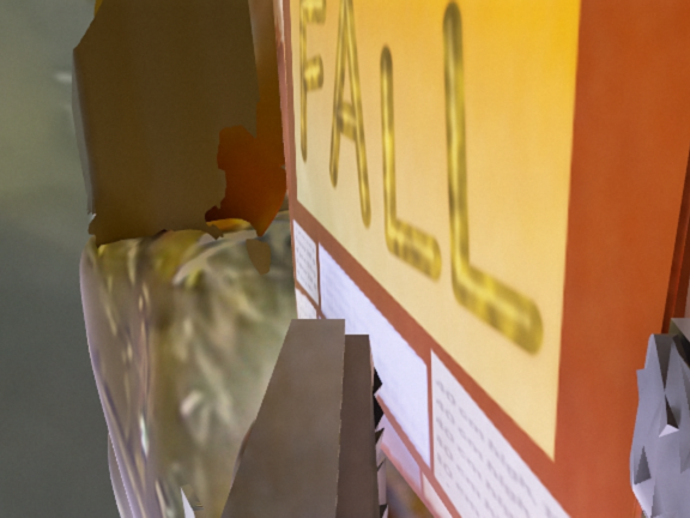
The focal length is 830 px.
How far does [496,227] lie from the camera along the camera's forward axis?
12.7cm

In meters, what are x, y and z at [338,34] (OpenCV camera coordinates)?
(-0.002, -0.055, 0.203)

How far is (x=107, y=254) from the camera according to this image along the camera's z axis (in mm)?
378

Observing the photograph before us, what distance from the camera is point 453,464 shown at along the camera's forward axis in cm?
15.7

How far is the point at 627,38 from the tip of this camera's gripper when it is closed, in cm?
4.5

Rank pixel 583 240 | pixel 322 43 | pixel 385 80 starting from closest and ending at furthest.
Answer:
pixel 583 240, pixel 385 80, pixel 322 43

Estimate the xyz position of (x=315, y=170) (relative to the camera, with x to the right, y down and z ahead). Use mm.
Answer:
(-9, -26, 243)

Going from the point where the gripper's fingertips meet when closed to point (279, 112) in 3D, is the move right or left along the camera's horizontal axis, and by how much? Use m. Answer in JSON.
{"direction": "left", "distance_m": 0.038}

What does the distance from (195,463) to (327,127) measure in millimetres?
157

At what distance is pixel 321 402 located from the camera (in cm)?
5.6

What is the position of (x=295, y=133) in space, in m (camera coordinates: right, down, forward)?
(-0.016, -0.040, 0.266)

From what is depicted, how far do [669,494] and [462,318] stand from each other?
83 millimetres

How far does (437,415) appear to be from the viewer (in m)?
0.16

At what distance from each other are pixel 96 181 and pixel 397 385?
254 millimetres

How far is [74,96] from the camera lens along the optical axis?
1.376ft

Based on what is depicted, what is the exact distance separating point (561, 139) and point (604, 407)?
0.112 ft

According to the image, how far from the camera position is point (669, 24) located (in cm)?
8.2

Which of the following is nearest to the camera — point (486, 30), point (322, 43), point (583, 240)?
point (583, 240)

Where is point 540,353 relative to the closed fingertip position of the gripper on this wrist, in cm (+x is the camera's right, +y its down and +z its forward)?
(1.4, 0.1, 4.7)

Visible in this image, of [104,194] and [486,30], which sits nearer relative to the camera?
[486,30]

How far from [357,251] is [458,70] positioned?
8.0cm

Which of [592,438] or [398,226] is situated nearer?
[592,438]

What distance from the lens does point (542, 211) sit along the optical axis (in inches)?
4.41

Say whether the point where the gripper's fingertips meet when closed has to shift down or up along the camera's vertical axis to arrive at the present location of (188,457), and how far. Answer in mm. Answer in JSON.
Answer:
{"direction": "down", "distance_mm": 64}

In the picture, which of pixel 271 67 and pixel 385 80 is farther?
pixel 271 67

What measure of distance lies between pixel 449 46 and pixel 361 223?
7.1 centimetres

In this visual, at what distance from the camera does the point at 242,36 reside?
0.923ft
